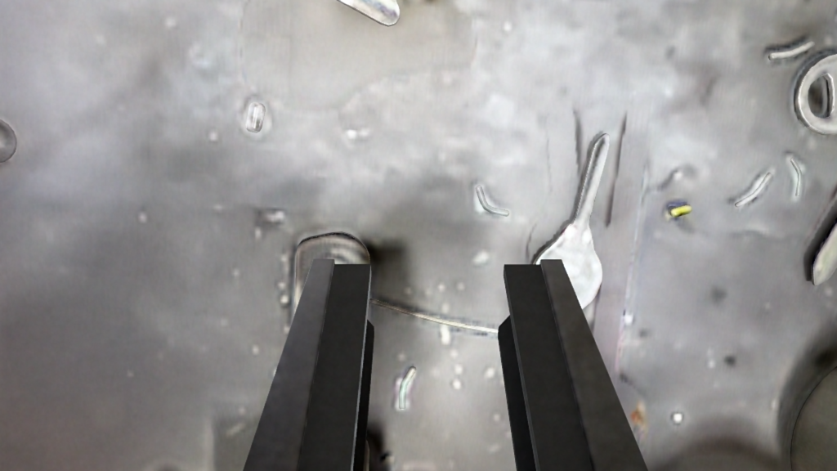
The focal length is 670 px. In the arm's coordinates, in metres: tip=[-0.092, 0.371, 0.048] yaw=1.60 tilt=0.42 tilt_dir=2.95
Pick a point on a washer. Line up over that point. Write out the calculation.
Washer: pixel (830, 63)
Spot straight below the gripper: (413, 250)
Gap right in the image: about 0.121 m
Gap up in the image: about 0.055 m
Image right, in the arm's axes = (cos(yaw), sin(yaw)) = (cos(1.60), sin(1.60)) = (-0.029, 1.000)
Image up, in the arm's axes = (-sin(yaw), cos(yaw)) = (-1.000, -0.029)
Move = gap right * image right + gap up * image up = 0.121 * (-0.029, 1.000) + 0.055 * (-1.000, -0.029) = (-0.059, 0.119) m
Goal = tip + move = (-0.092, 0.371) + (-0.059, 0.119) = (-0.151, 0.490) m
Distance to move = sqrt((-0.059)^2 + 0.119^2) = 0.133 m
Lined up already (within 0.02 m)? 0.133 >= 0.02, so no
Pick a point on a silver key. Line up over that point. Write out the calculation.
Silver key: pixel (570, 250)
Spot straight below the gripper: (413, 250)
Gap right in the image: about 0.045 m
Gap up in the image: about 0.001 m
Image right, in the arm's axes = (cos(yaw), sin(yaw)) = (cos(1.60), sin(1.60)) = (-0.029, 1.000)
Image up, in the arm's axes = (-sin(yaw), cos(yaw)) = (-1.000, -0.029)
Move = gap right * image right + gap up * image up = 0.045 * (-0.029, 1.000) + 0.001 * (-1.000, -0.029) = (-0.002, 0.045) m
Goal = tip + move = (-0.092, 0.371) + (-0.002, 0.045) = (-0.094, 0.416) m
Distance to move = sqrt((-0.002)^2 + 0.045^2) = 0.045 m
Lined up already (within 0.02 m)? 0.045 >= 0.02, so no
